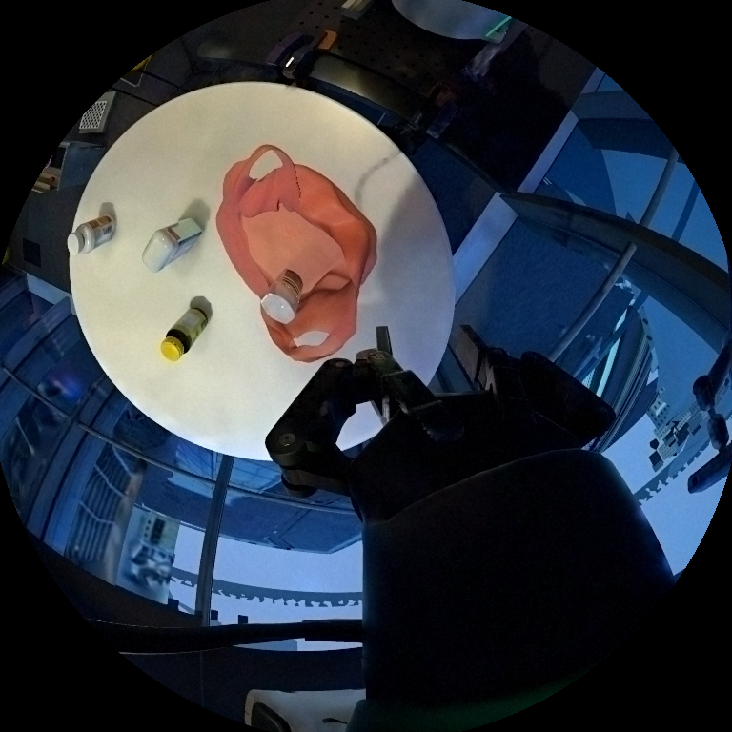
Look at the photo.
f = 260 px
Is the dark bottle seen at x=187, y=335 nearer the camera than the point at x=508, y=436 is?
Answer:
No
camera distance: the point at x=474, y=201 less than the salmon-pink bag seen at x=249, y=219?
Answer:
No
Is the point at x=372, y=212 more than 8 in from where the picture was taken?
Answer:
Yes
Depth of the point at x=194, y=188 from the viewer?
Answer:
27.1 cm
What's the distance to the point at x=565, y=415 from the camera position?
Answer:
8.9 cm
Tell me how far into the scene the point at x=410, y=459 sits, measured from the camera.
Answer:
7.2 cm
